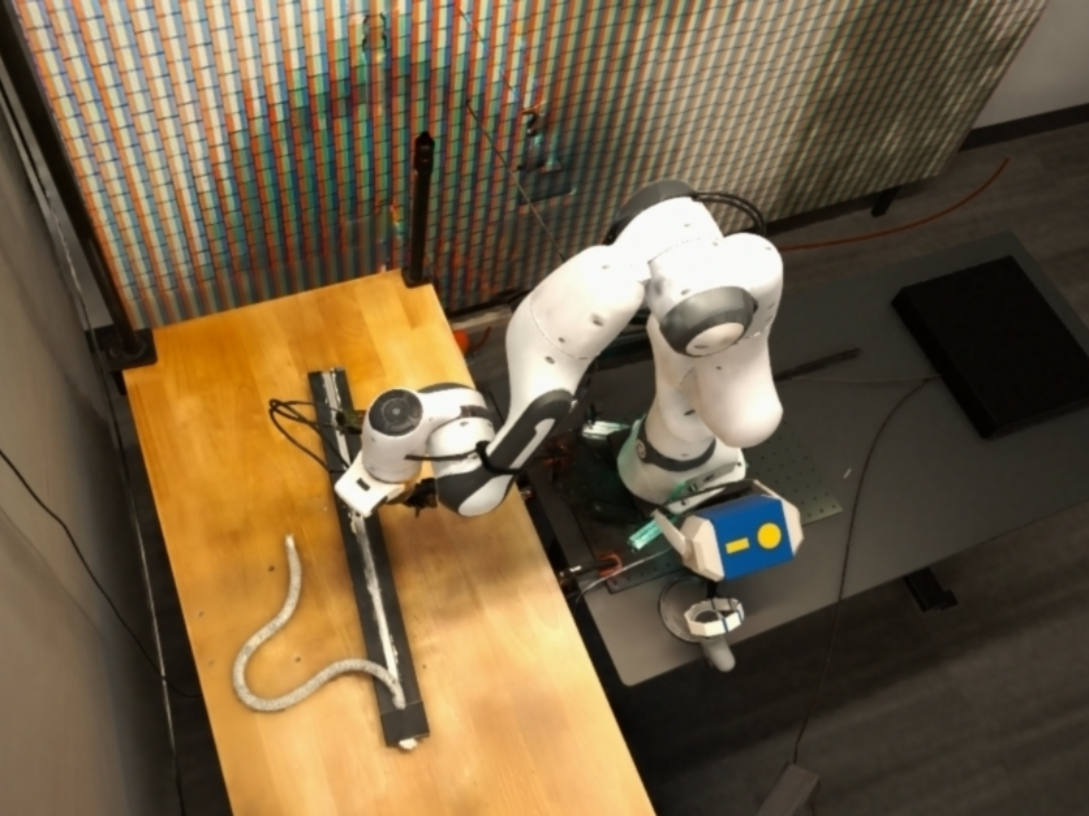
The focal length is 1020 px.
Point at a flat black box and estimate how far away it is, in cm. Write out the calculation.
Position in the image: (1006, 333)
Edges: (951, 272), (1049, 416)
Span in pixels = sqrt((1049 - 951)^2 + (416 - 272)^2) = 174 px
Real span: about 33.6 cm
Depth = focal length * real span / span in pixels = 1020 * 33.6 / 174 = 197.0 cm
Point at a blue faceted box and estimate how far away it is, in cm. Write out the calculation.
Position in the image: (732, 548)
Edges: (673, 547), (795, 508)
Span in pixels = sqrt((795 - 673)^2 + (547 - 508)^2) = 128 px
Real span: about 19.6 cm
Depth = focal length * real span / span in pixels = 1020 * 19.6 / 128 = 156.2 cm
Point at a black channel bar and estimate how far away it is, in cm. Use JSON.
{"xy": [383, 620], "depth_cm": 166.1}
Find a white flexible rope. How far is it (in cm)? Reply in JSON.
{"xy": [379, 673], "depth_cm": 158.9}
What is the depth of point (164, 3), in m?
1.64
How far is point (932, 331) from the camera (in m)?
1.96
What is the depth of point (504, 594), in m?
1.71
